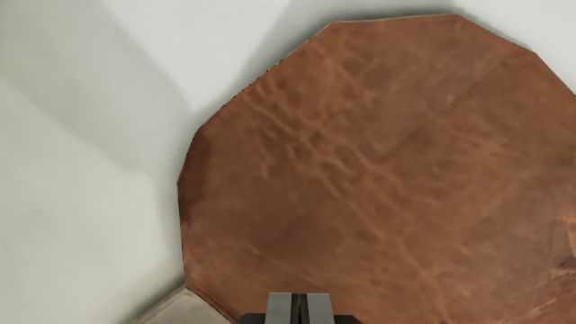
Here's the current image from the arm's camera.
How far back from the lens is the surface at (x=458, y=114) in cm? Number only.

16.7

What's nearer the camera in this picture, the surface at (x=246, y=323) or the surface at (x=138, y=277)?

surface at (x=246, y=323)

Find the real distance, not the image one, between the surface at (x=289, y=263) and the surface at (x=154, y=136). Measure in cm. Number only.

5.0

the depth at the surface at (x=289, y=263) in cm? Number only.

18.6

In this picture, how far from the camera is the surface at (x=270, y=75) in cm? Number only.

16.4

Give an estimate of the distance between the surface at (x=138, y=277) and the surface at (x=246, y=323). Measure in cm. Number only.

5.8

